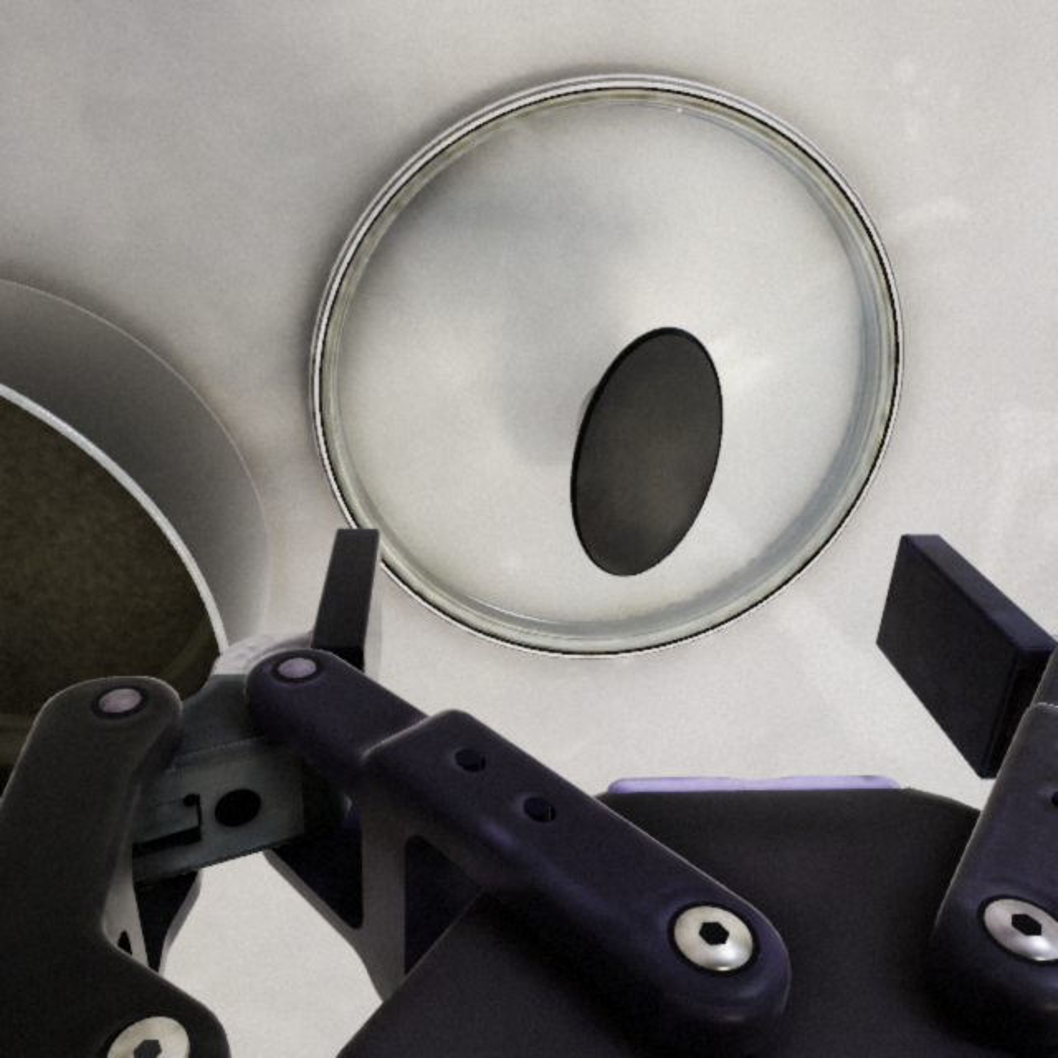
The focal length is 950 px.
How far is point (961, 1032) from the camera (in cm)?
7.3
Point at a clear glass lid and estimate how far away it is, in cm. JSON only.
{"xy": [562, 278], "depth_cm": 24.5}
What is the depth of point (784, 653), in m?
0.331
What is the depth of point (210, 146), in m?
0.248
